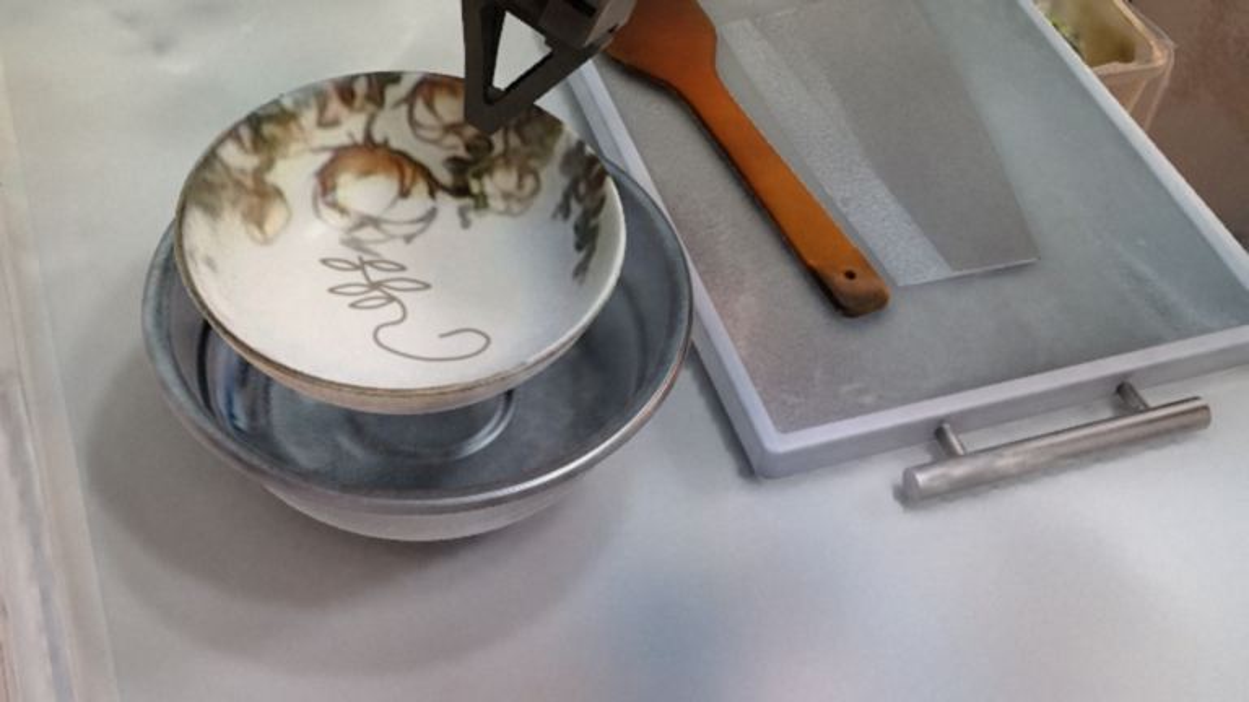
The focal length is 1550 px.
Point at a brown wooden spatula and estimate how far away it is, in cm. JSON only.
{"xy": [678, 49], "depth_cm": 83.3}
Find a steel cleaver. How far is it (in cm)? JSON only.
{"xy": [885, 73], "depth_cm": 83.5}
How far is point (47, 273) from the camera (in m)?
0.739
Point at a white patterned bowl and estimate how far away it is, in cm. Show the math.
Position in the image: (308, 265)
Opposite edges: (174, 242), (626, 242)
Size in the image = 626 − 174 = 452 px
Real size ≈ 18.0 cm
Depth = focal length × real size ÷ size in the image = 1550 × 18.0 ÷ 452 = 61.7 cm
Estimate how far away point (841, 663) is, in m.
0.630
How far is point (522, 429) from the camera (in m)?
0.695
